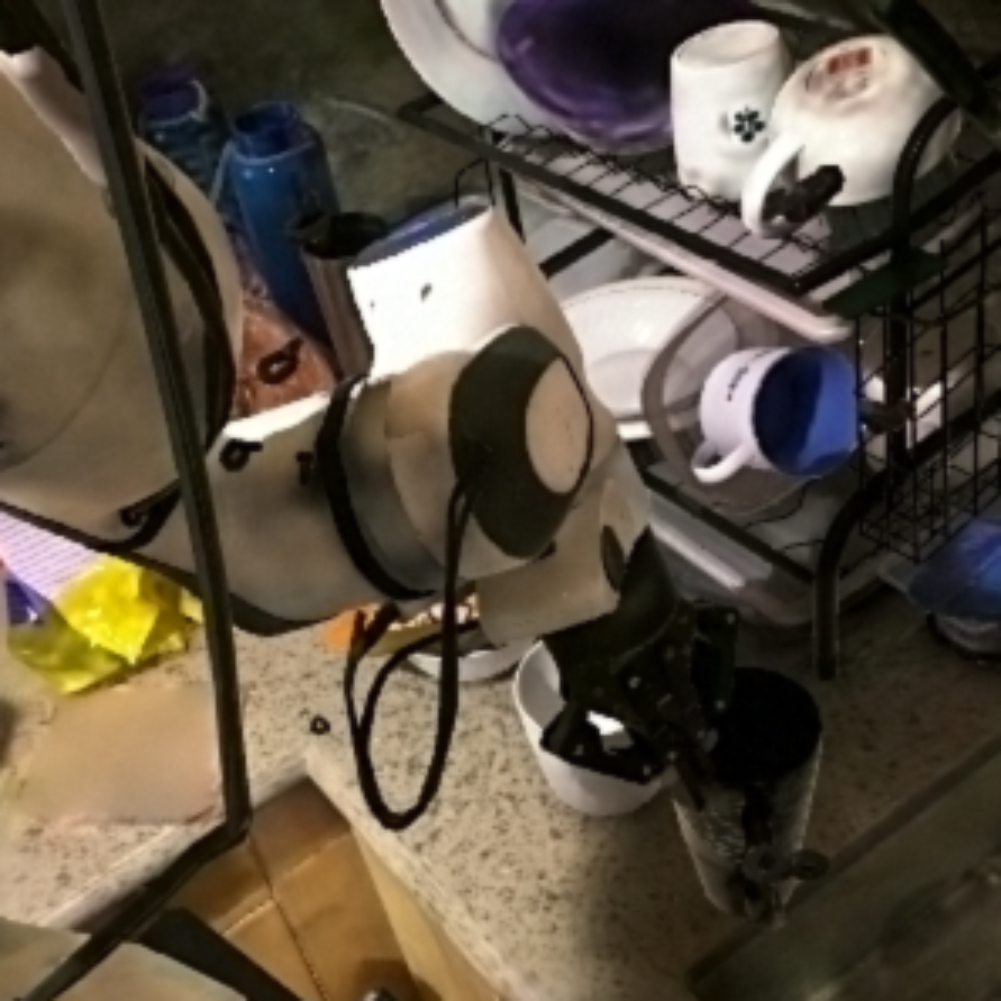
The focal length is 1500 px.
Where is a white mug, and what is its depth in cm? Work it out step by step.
Position in the image: (803, 436)
Opposite edges: (771, 347), (775, 471)
Size in the image = √((775 − 771)² + (471 − 347)²) = 124 px
True size ≈ 9.1 cm
Distance from the camera = focal length × true size ÷ size in the image = 1500 × 9.1 ÷ 124 = 110.1 cm
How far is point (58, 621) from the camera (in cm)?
126.1
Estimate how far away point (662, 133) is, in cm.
104.3
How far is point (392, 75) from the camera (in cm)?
159.3
